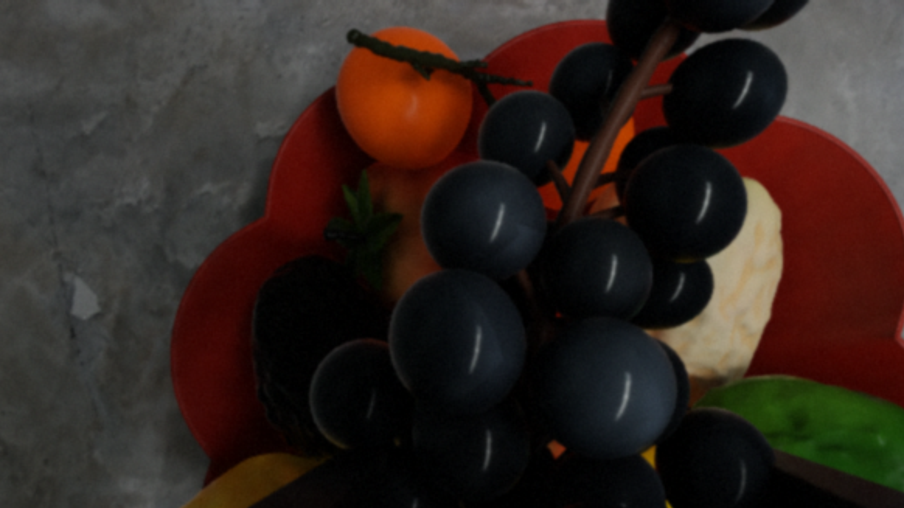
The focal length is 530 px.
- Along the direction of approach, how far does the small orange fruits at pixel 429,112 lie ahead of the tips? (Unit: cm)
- 7.1 centimetres.
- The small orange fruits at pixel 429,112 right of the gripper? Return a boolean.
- False
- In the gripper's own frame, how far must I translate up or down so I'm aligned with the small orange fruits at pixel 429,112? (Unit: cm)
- 7.1 centimetres up.
